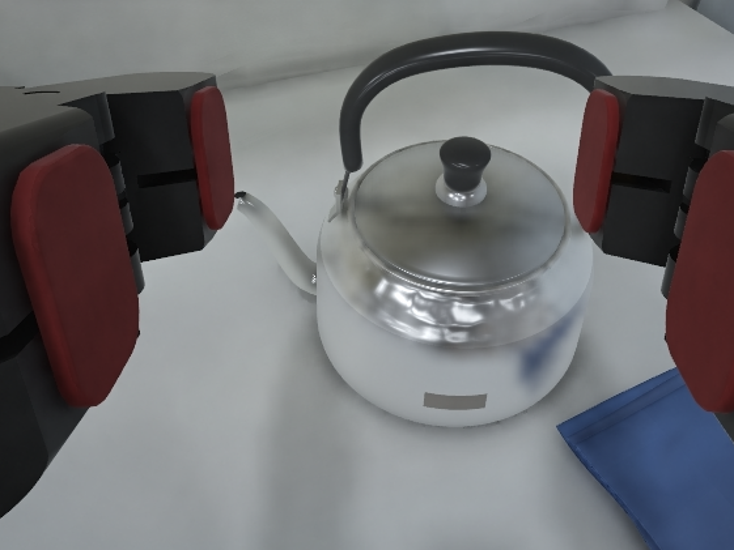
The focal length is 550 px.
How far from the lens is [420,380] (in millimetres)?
273

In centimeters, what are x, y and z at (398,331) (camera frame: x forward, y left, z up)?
(25.9, -1.5, -2.6)

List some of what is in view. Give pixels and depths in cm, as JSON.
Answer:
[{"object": "silver kettle", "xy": [457, 331], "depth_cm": 25.3}]

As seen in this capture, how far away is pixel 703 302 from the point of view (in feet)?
0.25

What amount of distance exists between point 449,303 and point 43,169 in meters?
0.20

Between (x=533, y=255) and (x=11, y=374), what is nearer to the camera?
(x=11, y=374)

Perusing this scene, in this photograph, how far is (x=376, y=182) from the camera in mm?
293

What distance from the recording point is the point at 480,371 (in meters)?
0.26

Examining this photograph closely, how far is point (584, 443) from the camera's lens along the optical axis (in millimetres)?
285

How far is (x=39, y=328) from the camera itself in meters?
0.07

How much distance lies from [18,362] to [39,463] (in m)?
0.01

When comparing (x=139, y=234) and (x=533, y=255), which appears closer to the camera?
(x=139, y=234)

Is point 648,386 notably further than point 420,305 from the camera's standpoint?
Yes

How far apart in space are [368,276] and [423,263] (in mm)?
28

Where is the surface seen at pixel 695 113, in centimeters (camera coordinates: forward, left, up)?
(11.2, -6.8, 3.4)

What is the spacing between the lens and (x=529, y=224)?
0.872 ft

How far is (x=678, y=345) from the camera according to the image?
0.09 metres
